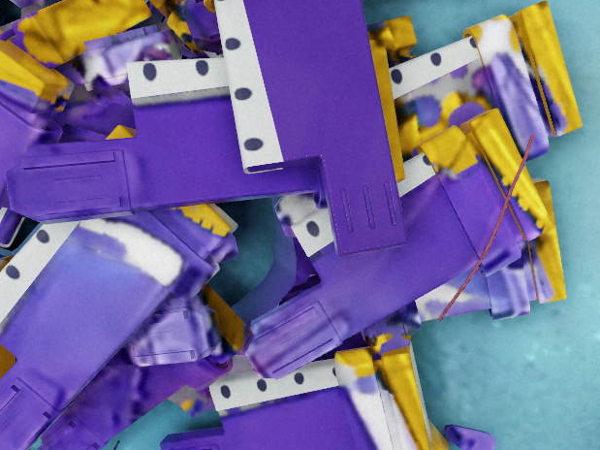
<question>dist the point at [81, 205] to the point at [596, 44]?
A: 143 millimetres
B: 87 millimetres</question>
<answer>A</answer>
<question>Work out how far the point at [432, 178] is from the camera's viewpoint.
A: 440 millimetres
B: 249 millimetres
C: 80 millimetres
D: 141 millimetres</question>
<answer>D</answer>
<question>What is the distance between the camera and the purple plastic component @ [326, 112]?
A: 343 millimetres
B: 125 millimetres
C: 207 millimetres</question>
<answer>B</answer>
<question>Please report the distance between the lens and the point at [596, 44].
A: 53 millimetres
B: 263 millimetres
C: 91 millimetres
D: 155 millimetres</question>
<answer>D</answer>
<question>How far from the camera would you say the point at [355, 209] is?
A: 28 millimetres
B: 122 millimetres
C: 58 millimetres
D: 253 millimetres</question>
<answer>B</answer>
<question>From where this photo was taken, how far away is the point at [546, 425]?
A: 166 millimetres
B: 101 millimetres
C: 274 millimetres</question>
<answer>A</answer>
